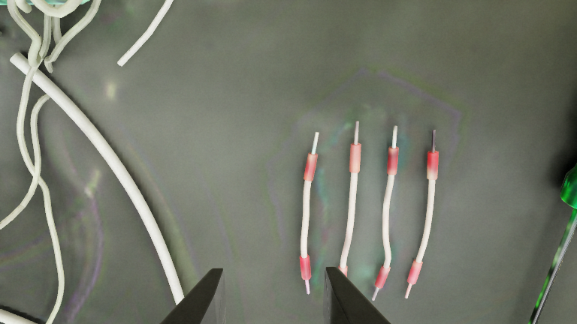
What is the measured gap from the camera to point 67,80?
15.7 cm

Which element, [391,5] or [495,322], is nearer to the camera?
[391,5]

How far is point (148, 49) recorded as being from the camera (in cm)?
15.3

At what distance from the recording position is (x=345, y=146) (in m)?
0.168

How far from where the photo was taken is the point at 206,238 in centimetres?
18.4

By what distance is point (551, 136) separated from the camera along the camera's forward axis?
0.168 metres

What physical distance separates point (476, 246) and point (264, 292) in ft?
0.297

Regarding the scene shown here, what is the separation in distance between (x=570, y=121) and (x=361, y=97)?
0.077m

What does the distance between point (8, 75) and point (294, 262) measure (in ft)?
0.413

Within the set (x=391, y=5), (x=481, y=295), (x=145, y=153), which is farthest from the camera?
(x=481, y=295)

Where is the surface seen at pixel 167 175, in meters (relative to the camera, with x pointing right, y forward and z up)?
(-0.046, 0.172, -0.005)

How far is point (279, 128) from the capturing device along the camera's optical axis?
16.5 cm

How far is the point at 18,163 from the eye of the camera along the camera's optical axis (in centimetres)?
16.9

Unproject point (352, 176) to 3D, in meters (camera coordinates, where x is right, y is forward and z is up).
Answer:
(0.024, 0.170, -0.005)

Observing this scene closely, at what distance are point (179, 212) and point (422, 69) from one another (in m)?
0.106

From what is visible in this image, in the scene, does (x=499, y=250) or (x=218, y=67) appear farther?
(x=499, y=250)

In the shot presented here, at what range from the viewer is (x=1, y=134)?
0.540ft

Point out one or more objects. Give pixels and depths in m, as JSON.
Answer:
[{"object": "green handled screwdriver", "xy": [571, 198], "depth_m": 0.166}, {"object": "short jumper wire", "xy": [312, 157], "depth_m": 0.166}]
